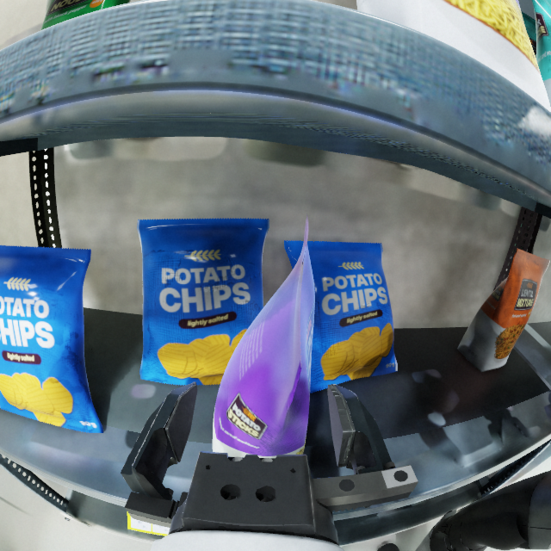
From the wrist cam's point of view, where is the blue chips bag seen at (208, 259) relative to the gripper's aim, horizontally and vertically?
A: left by 3.3 inches, up by 1.4 inches B: left by 3.3 inches, down by 1.4 inches C: right by 3.3 inches, down by 1.4 inches D: right by 3.3 inches, up by 1.4 inches
Answer: A
L/R offset to the point at (158, 275) from the tips?
A: right by 6.1 inches B: left by 6.1 inches
Answer: B
sideways move needed to align with the point at (256, 105)?
Answer: Left by 0.4 inches
What's the camera's distance to the blue chips bag seen at (208, 259)?
A: 25.6 inches B: 14.3 inches C: 45.7 inches
Answer: B
